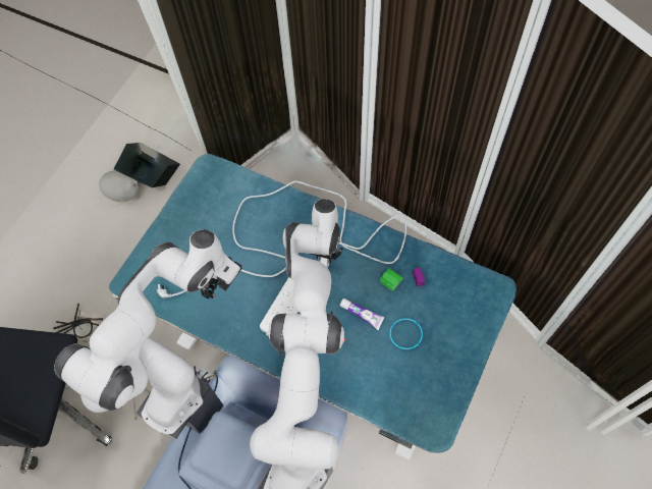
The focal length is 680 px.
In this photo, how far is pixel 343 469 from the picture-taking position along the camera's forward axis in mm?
2905

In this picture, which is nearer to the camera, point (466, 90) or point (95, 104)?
point (466, 90)

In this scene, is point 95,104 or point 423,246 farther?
point 95,104

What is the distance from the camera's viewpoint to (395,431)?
231.2 cm

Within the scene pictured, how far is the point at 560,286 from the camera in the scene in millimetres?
2682

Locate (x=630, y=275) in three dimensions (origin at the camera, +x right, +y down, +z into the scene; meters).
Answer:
(1.002, 0.102, 2.252)

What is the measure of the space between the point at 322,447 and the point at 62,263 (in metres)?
2.013

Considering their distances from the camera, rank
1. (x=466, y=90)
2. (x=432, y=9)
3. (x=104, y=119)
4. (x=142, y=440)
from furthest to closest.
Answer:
(x=104, y=119)
(x=142, y=440)
(x=466, y=90)
(x=432, y=9)

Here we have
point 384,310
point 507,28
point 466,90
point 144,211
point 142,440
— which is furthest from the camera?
point 144,211

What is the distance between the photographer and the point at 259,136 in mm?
3453

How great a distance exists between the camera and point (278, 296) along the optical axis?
251.1cm

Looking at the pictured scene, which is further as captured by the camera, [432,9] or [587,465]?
[587,465]

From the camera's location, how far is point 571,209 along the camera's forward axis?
2.324m

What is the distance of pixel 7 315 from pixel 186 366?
1642mm

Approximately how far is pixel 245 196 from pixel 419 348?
0.919 meters

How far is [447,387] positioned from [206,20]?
1637 millimetres

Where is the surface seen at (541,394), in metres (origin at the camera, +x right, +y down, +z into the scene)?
(0.952, 0.664, 3.017)

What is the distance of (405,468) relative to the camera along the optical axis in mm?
2899

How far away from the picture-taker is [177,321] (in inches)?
98.93

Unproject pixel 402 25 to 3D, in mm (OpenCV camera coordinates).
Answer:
(260, -739, 2309)

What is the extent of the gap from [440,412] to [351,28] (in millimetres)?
1407

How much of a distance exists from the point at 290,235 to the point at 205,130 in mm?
1098

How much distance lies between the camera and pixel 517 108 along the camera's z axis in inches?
88.55
